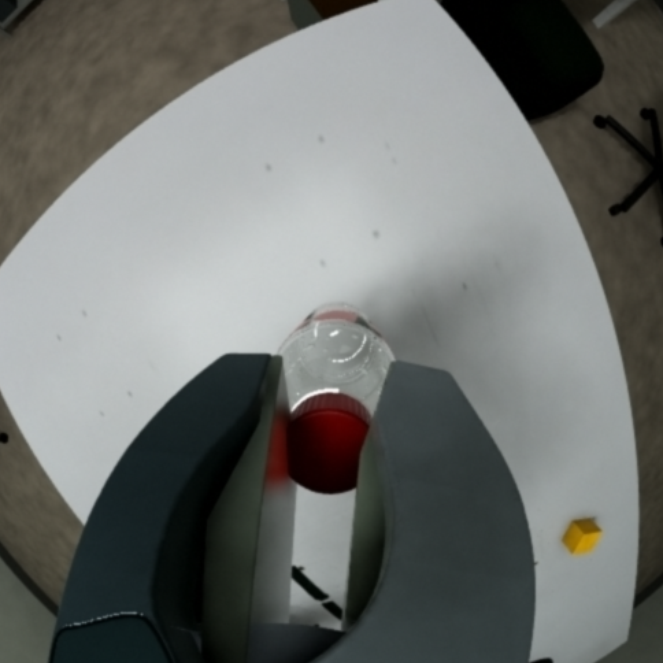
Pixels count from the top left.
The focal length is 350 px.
1. Please tell me the depth of pixel x=314, y=500 as seen from the camera.
37.5 cm.
2. How far does the camera sit from the yellow cube at x=580, y=536?
35.2 cm.
3. From this vantage point, how far off is pixel x=622, y=318?
107.6 cm.
4. Say the depth of pixel x=492, y=385.
34.9 cm.
5. Where along the depth axis is pixel x=523, y=462, counting from the camera?
36.5 cm.
